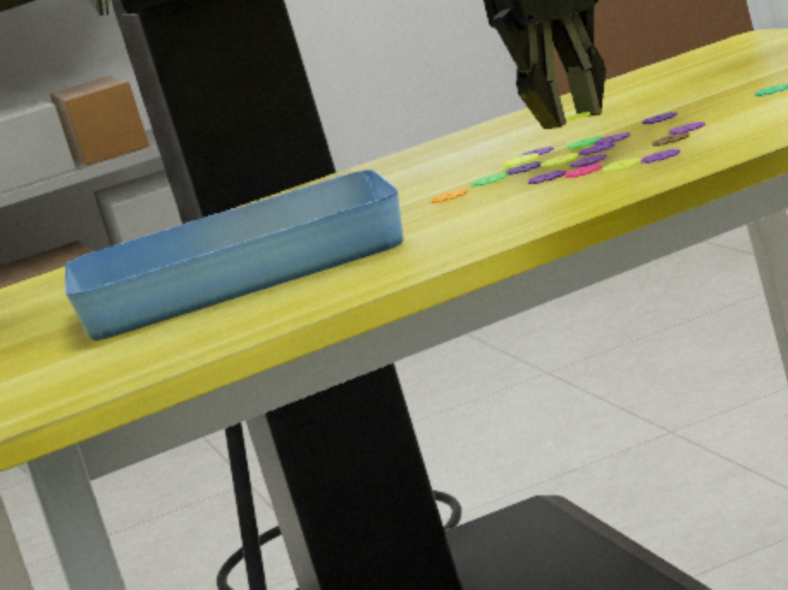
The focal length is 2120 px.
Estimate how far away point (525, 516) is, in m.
2.54
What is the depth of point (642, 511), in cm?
312.5
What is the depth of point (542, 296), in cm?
158.1
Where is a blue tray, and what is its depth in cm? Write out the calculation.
Location: (355, 222)
Edges: (70, 304), (398, 203)
Apparent size = √((398 - 70)² + (304 - 203)²) = 343 px
Physical size ≈ 25.6 cm
Depth = focal length · physical size / apparent size = 2120 · 25.6 / 343 = 158.2 cm
